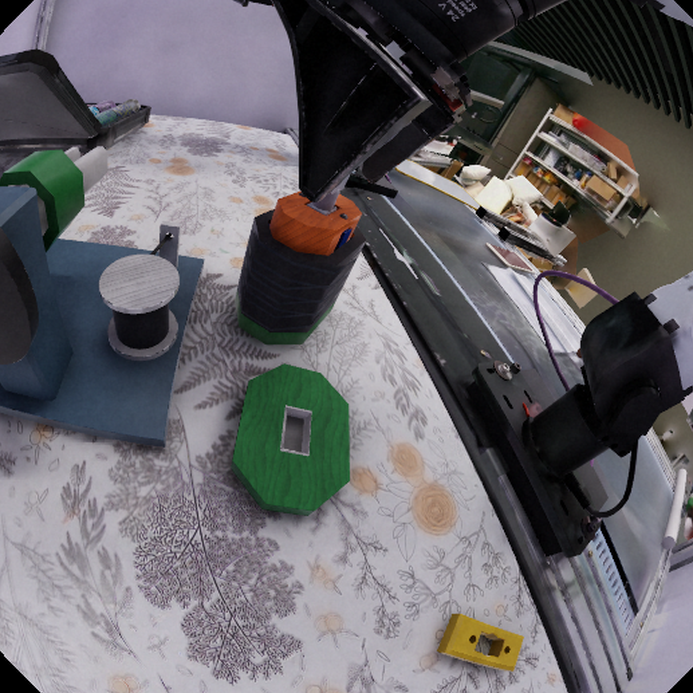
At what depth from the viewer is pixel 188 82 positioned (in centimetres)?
54.5

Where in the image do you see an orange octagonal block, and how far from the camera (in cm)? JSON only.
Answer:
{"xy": [298, 217], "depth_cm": 18.2}

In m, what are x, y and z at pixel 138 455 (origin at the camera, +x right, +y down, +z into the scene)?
(-0.117, 0.061, 0.149)

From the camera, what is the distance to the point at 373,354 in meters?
0.278

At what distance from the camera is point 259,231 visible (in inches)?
7.54

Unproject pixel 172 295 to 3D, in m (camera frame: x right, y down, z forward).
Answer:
(-0.098, -0.028, 0.162)

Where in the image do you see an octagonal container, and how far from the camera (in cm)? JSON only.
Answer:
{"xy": [295, 286], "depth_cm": 20.2}

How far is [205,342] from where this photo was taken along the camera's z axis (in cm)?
21.8

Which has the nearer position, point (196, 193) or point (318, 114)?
point (318, 114)

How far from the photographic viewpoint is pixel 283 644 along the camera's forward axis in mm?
112

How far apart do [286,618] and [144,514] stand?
9.1 centimetres

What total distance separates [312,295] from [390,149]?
123mm

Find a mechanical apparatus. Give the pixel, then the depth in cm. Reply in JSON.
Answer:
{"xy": [14, 350], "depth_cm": 8.5}

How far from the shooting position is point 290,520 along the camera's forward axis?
16.2cm

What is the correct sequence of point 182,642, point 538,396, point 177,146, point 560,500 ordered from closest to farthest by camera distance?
point 182,642 → point 560,500 → point 538,396 → point 177,146

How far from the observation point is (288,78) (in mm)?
629

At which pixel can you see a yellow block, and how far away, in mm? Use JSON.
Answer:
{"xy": [503, 658], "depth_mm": 119}

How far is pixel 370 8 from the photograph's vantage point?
0.310 ft

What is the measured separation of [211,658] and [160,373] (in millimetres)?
164

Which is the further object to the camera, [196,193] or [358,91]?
[196,193]

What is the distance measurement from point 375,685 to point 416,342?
0.977 ft
